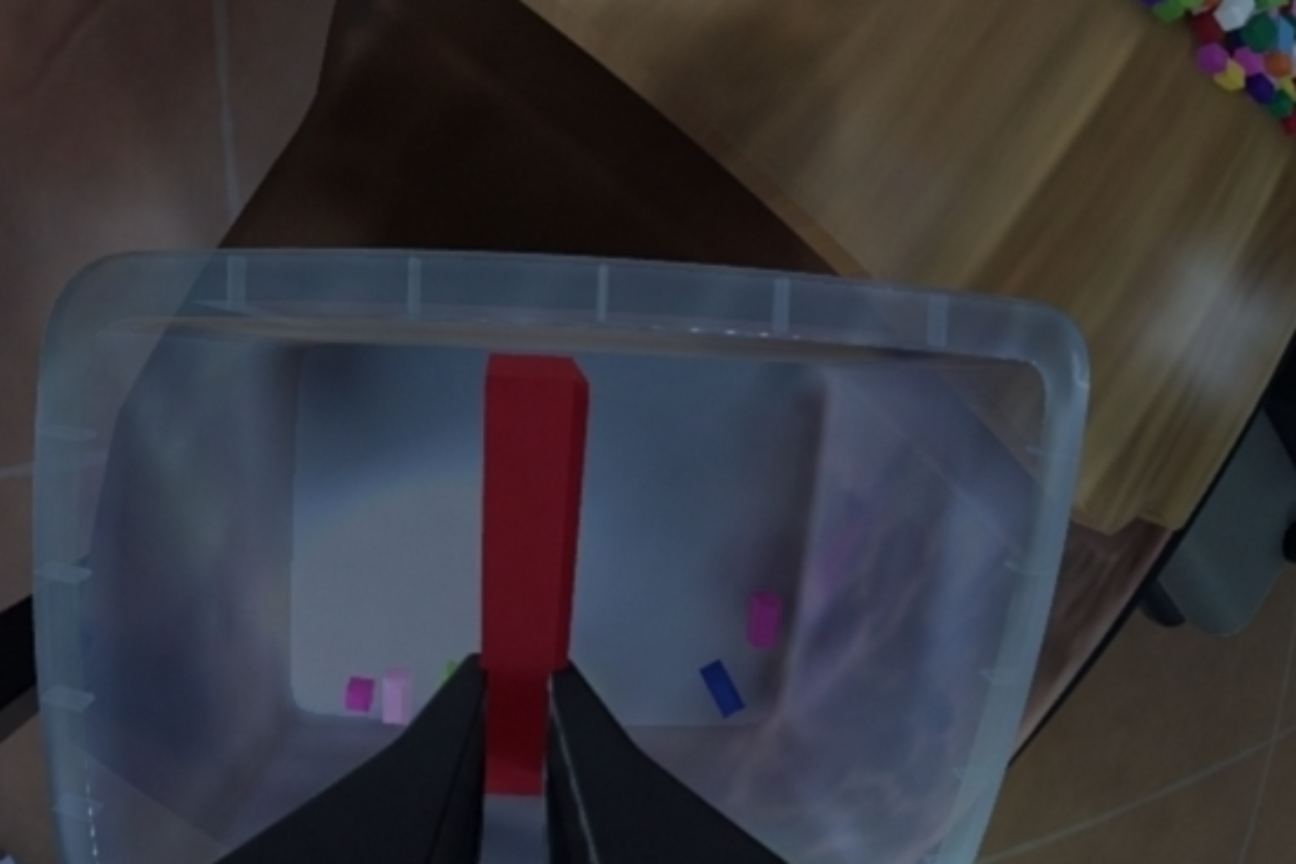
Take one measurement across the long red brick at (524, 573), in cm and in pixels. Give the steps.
True size ≈ 1.1 cm
Endpoints: (481, 573), (574, 575)
Size in pixels = √((574 − 481)² + (575 − 573)²) = 93 px
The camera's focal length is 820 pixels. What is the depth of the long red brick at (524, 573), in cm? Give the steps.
Depth = focal length × true size / size in pixels = 820 × 1.1 / 93 = 9.7 cm
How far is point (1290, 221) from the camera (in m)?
0.230
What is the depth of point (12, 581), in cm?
69.1
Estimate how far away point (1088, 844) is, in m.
0.793
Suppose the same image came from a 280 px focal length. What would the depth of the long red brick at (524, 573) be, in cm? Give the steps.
Depth = focal length × true size / size in pixels = 280 × 1.1 / 93 = 3.3 cm
